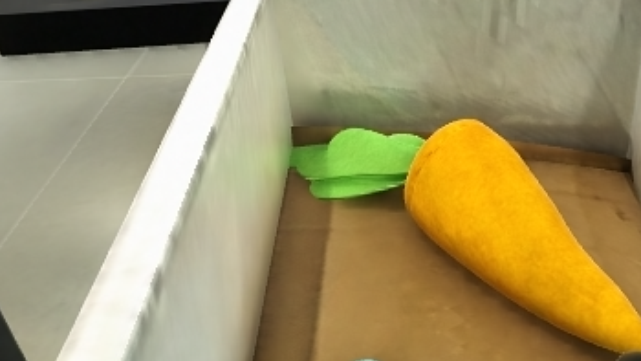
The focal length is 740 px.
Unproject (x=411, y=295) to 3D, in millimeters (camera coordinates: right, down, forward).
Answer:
(30, 38, 239)

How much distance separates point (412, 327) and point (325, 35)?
0.443ft

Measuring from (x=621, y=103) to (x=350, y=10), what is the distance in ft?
0.40

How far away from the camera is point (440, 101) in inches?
12.59

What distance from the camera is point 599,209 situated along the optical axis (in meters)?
0.30

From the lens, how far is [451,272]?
25.1 cm

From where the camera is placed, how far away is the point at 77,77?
1.75 m

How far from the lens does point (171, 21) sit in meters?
1.83

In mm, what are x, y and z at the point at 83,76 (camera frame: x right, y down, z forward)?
(-506, -220, 1757)

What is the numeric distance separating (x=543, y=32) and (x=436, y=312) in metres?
0.14

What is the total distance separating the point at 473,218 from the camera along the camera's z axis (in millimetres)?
235

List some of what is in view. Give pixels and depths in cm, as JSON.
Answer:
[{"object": "carrot plushie", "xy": [517, 240], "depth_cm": 22.4}]

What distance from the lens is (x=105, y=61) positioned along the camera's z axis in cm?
181.9

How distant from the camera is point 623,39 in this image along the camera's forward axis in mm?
299
